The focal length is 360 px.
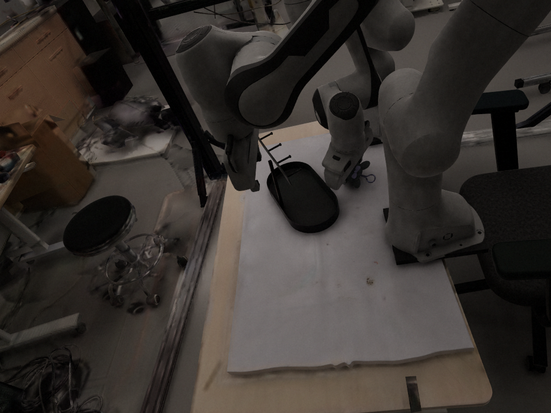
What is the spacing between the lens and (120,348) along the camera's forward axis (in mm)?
1665

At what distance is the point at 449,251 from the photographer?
812mm

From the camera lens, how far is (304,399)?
727 millimetres

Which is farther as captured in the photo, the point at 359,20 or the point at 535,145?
the point at 535,145

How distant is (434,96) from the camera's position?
0.553 meters

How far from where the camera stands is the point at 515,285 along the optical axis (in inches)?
36.75

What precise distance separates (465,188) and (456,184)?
627 mm

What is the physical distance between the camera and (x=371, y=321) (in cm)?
77.5

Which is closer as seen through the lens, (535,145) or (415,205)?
(415,205)

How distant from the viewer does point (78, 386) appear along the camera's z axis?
159.6 cm

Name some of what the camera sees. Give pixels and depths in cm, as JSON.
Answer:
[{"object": "stool", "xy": [82, 230], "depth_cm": 156.8}, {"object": "black holder", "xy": [294, 188], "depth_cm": 111.9}]

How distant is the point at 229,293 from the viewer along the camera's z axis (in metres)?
0.952

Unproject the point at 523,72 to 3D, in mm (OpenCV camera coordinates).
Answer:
(1551, -840, 2204)

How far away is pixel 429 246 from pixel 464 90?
0.397 metres

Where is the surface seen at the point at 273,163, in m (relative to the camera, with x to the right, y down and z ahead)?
(-0.004, -0.148, 1.238)

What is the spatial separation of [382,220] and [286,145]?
0.491 metres

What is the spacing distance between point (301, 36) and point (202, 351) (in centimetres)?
72.3

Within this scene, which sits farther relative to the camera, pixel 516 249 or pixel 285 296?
pixel 285 296
